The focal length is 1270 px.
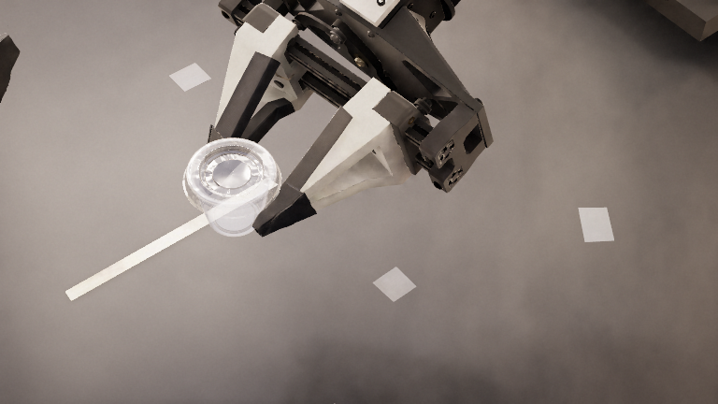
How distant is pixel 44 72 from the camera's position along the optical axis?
860mm

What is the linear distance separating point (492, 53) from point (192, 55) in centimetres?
20.9

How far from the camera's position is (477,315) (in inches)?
29.25

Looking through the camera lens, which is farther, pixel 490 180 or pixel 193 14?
pixel 193 14

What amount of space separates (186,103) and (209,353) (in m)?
0.20

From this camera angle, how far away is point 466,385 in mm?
712

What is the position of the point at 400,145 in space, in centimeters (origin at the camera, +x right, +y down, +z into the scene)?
(2.0, -2.8, 62.0)

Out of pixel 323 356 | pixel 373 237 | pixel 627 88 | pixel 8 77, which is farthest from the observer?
pixel 627 88

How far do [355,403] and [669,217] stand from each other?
0.24 meters

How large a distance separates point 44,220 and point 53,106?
97mm

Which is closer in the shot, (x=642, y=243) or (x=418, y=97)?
(x=418, y=97)

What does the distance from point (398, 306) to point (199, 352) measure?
4.69 inches

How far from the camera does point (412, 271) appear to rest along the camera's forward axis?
76.2 cm

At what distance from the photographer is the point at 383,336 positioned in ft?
2.40

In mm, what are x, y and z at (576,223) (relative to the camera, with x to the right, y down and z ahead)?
(136, 14, 790)

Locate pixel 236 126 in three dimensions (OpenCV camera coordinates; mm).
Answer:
(-61, -38, 631)

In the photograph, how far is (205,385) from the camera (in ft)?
2.32

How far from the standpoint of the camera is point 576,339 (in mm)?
734

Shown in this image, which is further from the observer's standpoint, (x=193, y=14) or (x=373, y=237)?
(x=193, y=14)

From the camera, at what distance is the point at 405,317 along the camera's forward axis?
2.429 feet

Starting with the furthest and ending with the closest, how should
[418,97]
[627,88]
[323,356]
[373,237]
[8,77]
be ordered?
[627,88]
[373,237]
[323,356]
[418,97]
[8,77]

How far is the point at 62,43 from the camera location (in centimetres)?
87.8

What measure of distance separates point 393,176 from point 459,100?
0.06 meters
